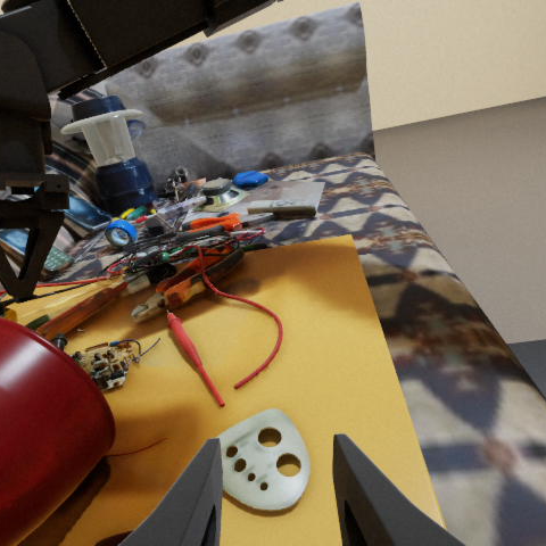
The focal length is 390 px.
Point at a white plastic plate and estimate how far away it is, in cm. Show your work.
Location: (278, 498)
Edges: (258, 413), (270, 510)
Size in pixels = √((270 − 258)² + (510 − 413)²) = 98 px
True size ≈ 6.0 cm
Distance = focal length × true size ÷ size in pixels = 390 × 6.0 ÷ 98 = 23.9 cm
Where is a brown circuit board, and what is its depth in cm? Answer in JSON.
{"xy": [110, 371], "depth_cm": 33.7}
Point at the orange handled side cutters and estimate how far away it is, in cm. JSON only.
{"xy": [166, 289], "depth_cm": 43.9}
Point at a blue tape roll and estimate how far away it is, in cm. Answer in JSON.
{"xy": [110, 237], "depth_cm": 64.0}
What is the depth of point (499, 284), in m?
1.04
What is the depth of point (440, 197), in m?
1.59
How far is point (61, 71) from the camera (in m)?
0.32
